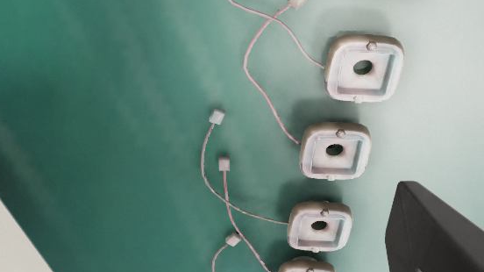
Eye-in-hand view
Q1. How far should I advance the hand so its fingertips are level with the point at 202,105 (mm)?
A1. 115

Q2. How far should I advance the hand so its fingertips are level with the point at 231,242 (mm)?
A2. 111

Q3. How far do I need to slide sideways to line up with the point at 231,242 (mm)? Count right as positive.
A3. +15

